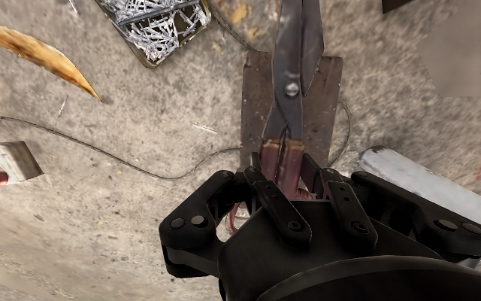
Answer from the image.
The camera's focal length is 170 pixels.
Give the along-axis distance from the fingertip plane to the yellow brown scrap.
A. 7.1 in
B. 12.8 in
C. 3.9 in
C
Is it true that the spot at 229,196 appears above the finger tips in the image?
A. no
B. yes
A
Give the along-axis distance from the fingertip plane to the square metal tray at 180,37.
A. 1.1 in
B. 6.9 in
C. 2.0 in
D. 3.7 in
D
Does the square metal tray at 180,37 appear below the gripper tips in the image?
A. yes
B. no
B
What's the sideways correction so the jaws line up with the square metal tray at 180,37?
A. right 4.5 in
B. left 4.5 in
B
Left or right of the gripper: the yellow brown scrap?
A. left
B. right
A
